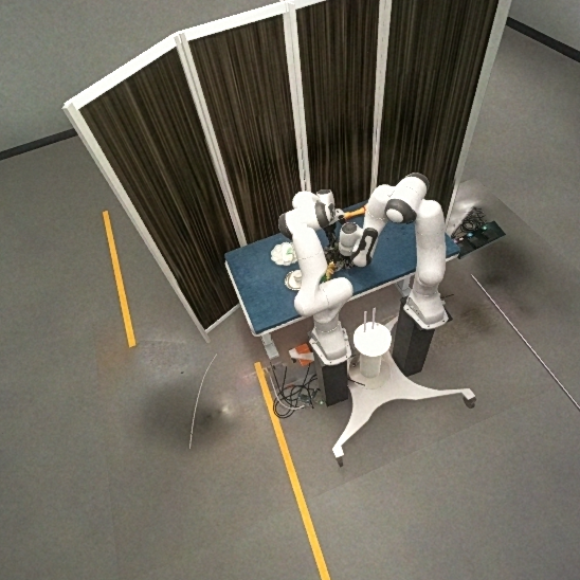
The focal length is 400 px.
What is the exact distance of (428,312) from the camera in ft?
6.122

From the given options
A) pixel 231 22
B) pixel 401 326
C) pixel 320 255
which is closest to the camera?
pixel 320 255

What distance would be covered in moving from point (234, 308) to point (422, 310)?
1.448 meters

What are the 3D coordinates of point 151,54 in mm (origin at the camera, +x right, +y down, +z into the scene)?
(-550, -938, 1640)

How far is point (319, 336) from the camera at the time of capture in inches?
72.24

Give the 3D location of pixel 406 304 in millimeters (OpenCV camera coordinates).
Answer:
(578, 71, 1975)

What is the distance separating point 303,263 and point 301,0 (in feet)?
3.760

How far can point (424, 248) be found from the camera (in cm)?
161.1

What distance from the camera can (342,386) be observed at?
2.286m

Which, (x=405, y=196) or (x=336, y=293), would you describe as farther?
(x=336, y=293)

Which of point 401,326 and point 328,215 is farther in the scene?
point 401,326

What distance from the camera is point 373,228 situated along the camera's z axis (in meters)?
1.687

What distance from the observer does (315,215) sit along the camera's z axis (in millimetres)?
1591

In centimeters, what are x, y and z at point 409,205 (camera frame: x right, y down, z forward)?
(43.5, -30.6, 147.3)

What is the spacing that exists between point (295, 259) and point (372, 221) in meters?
0.677

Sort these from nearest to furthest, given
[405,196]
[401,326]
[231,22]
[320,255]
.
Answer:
[405,196] → [320,255] → [231,22] → [401,326]

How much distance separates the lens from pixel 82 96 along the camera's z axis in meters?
1.504

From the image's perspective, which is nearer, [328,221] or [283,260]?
[328,221]

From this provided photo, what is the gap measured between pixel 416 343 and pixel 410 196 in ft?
3.159

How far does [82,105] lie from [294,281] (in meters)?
1.217

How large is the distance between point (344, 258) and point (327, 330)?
43.2 centimetres

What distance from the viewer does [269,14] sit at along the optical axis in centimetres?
176.4

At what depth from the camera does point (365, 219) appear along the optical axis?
5.573ft
